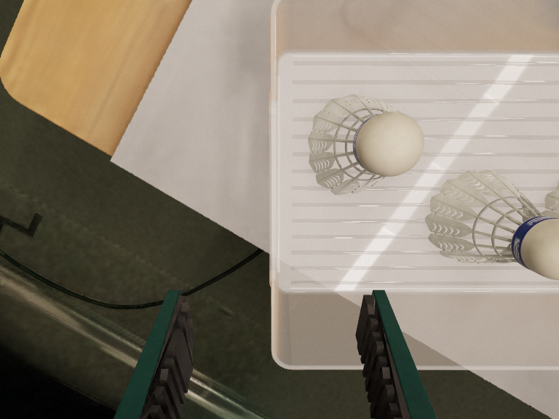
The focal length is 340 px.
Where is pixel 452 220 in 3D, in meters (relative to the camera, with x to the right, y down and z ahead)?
(0.099, 0.006, 0.195)

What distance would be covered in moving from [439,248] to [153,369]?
18.3 cm

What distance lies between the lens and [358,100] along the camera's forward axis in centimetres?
18.5

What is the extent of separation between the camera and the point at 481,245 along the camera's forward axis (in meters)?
0.181

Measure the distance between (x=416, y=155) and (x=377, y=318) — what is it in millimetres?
64

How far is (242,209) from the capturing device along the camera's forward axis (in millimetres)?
218

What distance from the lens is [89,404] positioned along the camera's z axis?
3.247ft

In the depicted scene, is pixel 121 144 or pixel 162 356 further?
pixel 121 144

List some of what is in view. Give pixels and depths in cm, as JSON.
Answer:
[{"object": "white shuttlecock", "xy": [526, 252], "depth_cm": 15.1}]

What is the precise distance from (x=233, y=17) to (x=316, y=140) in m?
0.086

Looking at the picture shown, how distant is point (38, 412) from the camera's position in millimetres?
900

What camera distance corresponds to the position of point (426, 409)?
8.5cm

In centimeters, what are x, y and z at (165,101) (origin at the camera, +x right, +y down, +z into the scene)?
(-6.8, -6.5, 20.6)

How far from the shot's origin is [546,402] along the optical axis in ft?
0.804

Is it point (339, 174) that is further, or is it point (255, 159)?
point (255, 159)

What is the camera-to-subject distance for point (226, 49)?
20.0cm

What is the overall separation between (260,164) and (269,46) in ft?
0.224

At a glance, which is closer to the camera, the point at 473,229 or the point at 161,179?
the point at 473,229
